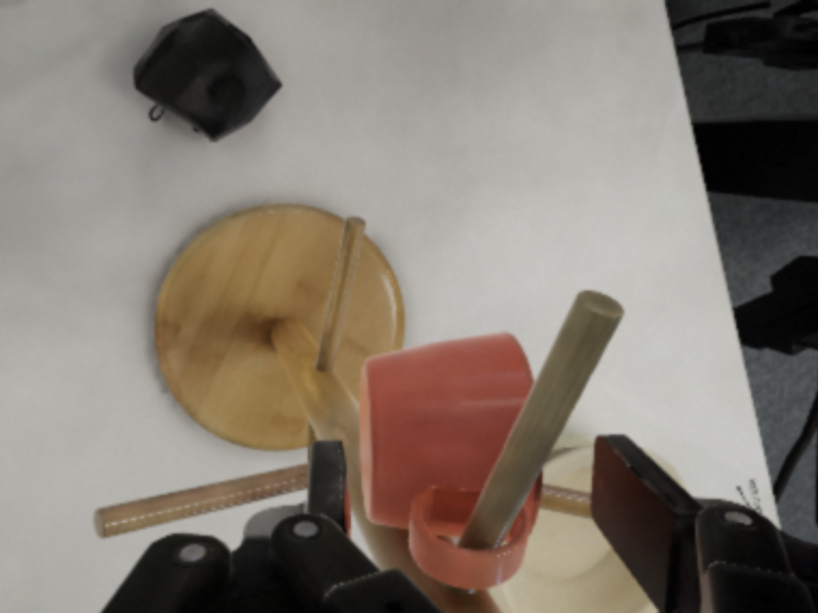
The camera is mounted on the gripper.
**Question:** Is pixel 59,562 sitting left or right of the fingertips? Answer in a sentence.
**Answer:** Relative to the end effector, pixel 59,562 falls on the left.

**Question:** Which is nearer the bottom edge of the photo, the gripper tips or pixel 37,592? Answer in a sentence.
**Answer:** Pixel 37,592 is closer to the bottom edge than the gripper tips.

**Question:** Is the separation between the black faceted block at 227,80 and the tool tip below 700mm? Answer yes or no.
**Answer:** Yes

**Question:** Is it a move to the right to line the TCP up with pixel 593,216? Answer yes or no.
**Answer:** Yes

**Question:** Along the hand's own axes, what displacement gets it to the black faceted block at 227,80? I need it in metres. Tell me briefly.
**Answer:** Shift 0.085m left, 0.111m up and 0.242m forward.

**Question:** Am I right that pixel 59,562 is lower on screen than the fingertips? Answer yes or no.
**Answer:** Yes.

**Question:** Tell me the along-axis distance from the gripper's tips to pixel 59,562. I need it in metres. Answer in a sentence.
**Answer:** Projected onto the approach axis, the distance from the fingertips to pixel 59,562 comes to 0.267m.

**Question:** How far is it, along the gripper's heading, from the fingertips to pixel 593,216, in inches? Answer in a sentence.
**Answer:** The fingertips would draw even with pixel 593,216 after a forward move of 13.3in.

